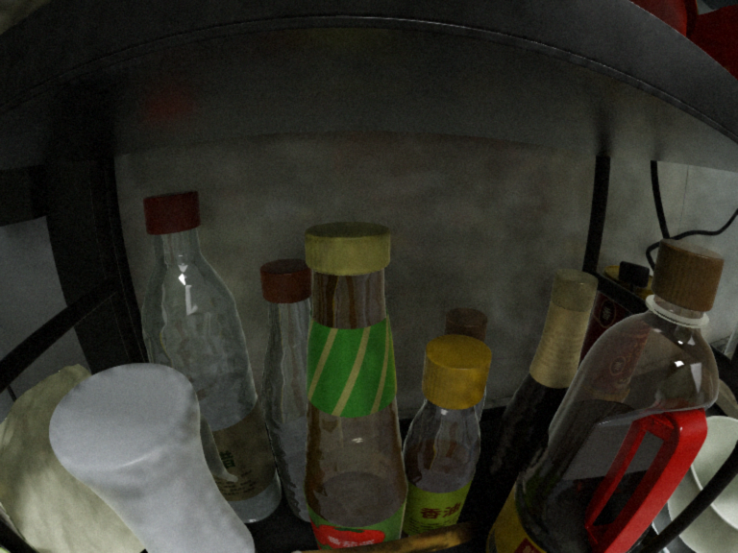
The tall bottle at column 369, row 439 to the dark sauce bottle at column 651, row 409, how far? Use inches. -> Around 4.5 in.
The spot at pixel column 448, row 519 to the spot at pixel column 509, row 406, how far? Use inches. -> Around 3.7 in.
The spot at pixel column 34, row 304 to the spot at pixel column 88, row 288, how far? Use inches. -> Around 4.2 in.
